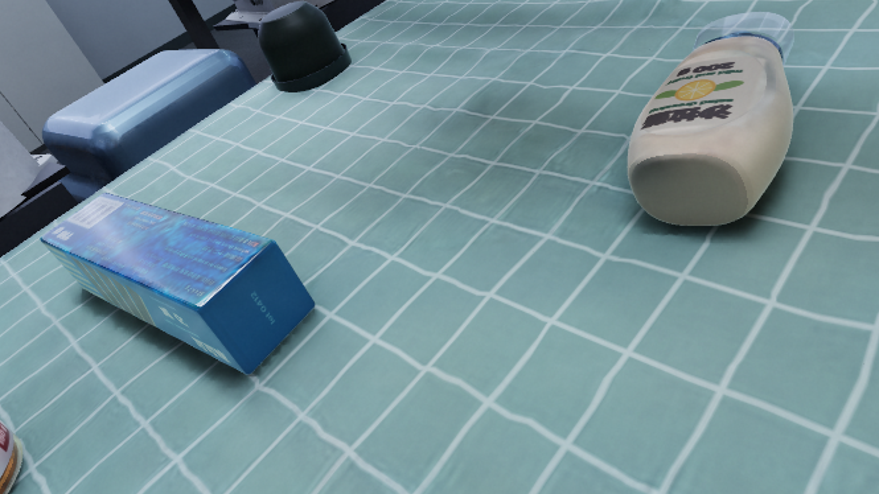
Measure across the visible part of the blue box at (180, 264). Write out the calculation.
Physical size ≈ 7.0 cm
Edges: (150, 323), (204, 219)
Size in the image = √((204 − 150)² + (323 − 219)²) = 117 px
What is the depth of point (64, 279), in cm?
46.9
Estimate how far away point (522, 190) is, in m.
0.379
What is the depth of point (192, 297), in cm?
30.4
